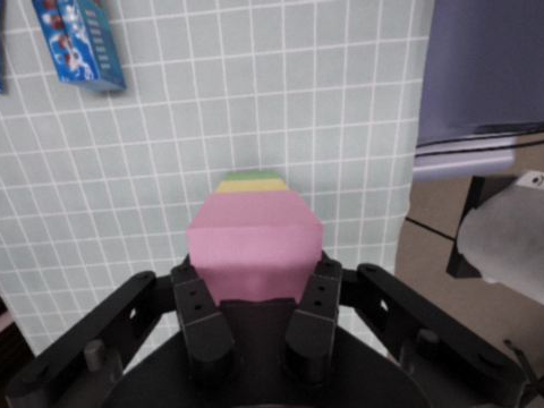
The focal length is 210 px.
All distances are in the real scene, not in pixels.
distance from the point at (x=22, y=356) to the point at (x=268, y=91) is roughly 37.4in
The estimated depth of the long blue box at (x=82, y=67) from the camera is 8.0in.
The camera is separated from the point at (x=356, y=292) by 4.3in.
Looking through the camera, the point at (x=177, y=194) is about 12.2in away.
Between the point at (x=268, y=91) and the point at (x=22, y=356), the one more in the foreground is the point at (x=268, y=91).
From the lens, the point at (x=316, y=163) is about 12.7in away.
